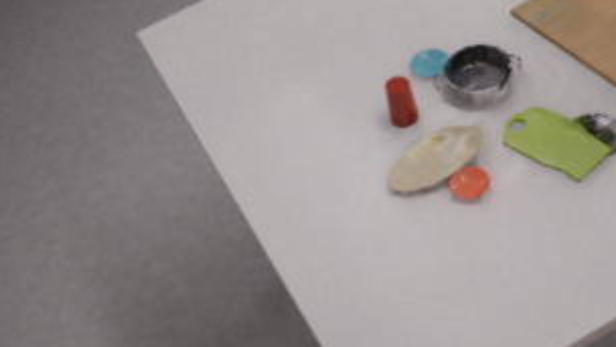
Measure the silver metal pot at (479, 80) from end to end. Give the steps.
Real size: about 9.8 cm
Edge pixels: (449, 58), (508, 88)
Apparent size = sqrt((508 - 449)^2 + (88 - 58)^2) = 66 px
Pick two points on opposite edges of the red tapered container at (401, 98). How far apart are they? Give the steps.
Real size: about 7.4 cm
Edge pixels: (398, 77), (405, 127)
Apparent size = sqrt((405 - 398)^2 + (127 - 77)^2) = 50 px
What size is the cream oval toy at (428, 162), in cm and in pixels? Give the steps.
Real size: about 15.1 cm
Edge pixels: (391, 186), (481, 129)
Apparent size = sqrt((481 - 391)^2 + (186 - 129)^2) = 107 px
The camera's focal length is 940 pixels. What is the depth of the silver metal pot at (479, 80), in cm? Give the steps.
Depth = focal length * real size / apparent size = 940 * 9.8 / 66 = 139.6 cm
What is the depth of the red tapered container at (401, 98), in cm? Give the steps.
Depth = focal length * real size / apparent size = 940 * 7.4 / 50 = 139.1 cm
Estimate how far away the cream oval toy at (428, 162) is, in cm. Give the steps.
Depth = focal length * real size / apparent size = 940 * 15.1 / 107 = 132.7 cm
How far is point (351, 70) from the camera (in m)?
1.443
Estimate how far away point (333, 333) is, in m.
1.158
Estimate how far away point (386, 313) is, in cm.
116.2
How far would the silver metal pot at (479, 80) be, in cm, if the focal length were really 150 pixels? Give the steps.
Depth = focal length * real size / apparent size = 150 * 9.8 / 66 = 22.3 cm
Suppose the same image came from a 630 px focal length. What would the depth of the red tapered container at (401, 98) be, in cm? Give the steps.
Depth = focal length * real size / apparent size = 630 * 7.4 / 50 = 93.2 cm
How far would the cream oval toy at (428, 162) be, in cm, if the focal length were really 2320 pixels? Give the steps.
Depth = focal length * real size / apparent size = 2320 * 15.1 / 107 = 327.4 cm
